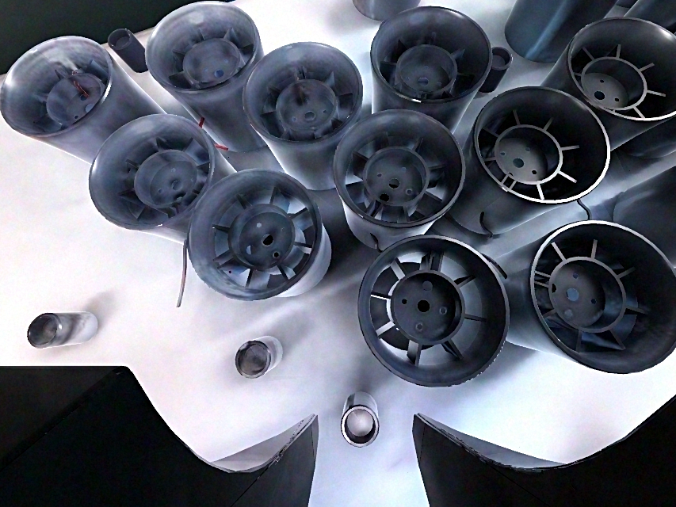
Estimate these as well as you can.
Distance, the surface at (x=414, y=278) to the metal cylinder at (x=356, y=431)?
Answer: 78 millimeters
Let me know whether the metal cylinder at (x=356, y=431) is farther from the camera than 90 millimeters. Yes or no?
Answer: yes
Does the surface at (x=567, y=110) appear deeper in the image than the surface at (x=159, y=66)? Yes or no?
Answer: no
Depth reading at the surface at (x=414, y=278)?
Answer: 113 millimeters
Depth of the surface at (x=50, y=55) from the viewer?
Answer: 146 millimeters
Give an estimate of the distance between the surface at (x=159, y=66) and the surface at (x=338, y=115).
Answer: 93 millimeters
Report the point-to-point distance between the surface at (x=567, y=110) and the surface at (x=50, y=55).
Answer: 257 millimeters
Please tell me whether the surface at (x=338, y=115) or the surface at (x=487, y=78) is farther from the camera.
Answer: the surface at (x=487, y=78)
